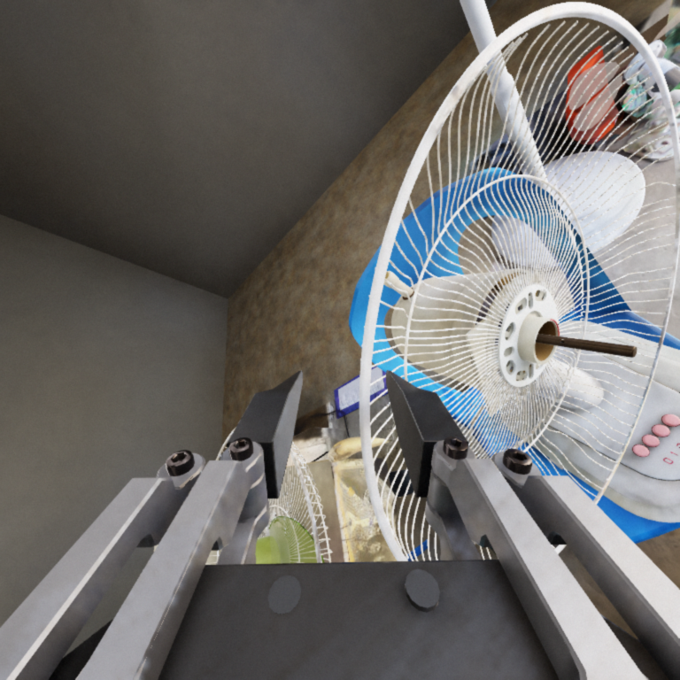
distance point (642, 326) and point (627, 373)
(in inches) about 5.1 inches
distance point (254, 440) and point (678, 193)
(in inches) about 17.4 inches
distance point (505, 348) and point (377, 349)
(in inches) about 11.7 inches
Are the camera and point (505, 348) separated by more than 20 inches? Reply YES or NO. NO
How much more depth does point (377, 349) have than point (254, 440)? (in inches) about 17.8 inches
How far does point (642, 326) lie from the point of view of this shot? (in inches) about 18.7 inches
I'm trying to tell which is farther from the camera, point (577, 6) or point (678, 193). point (678, 193)
